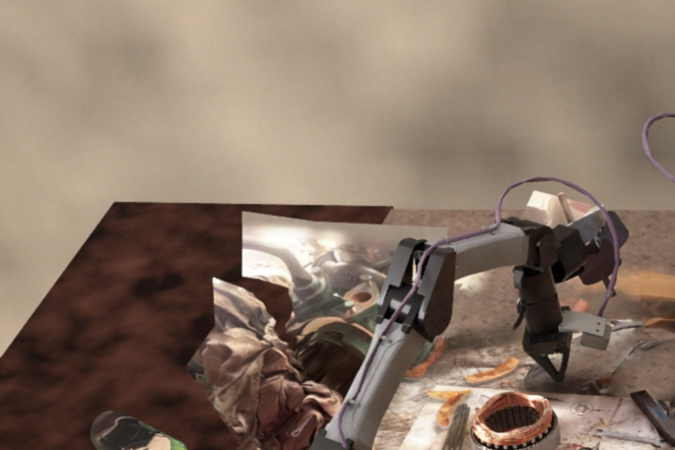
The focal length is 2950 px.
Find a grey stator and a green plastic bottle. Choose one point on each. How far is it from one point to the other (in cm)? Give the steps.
Grey stator: pixel (535, 437), depth ≈ 433.1 cm
Green plastic bottle: pixel (140, 442), depth ≈ 449.9 cm
Difference in the image plane ≈ 59.4 cm
Depth difference = 449.9 - 433.1 = 16.8 cm
Total distance = √(difference in the image plane² + depth difference²) = √(59.4² + 16.8²) = 61.7 cm
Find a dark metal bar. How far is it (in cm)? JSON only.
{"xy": [658, 424], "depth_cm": 437.4}
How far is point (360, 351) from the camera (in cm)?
450.4
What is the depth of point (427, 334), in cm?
423.5
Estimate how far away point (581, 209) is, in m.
4.84
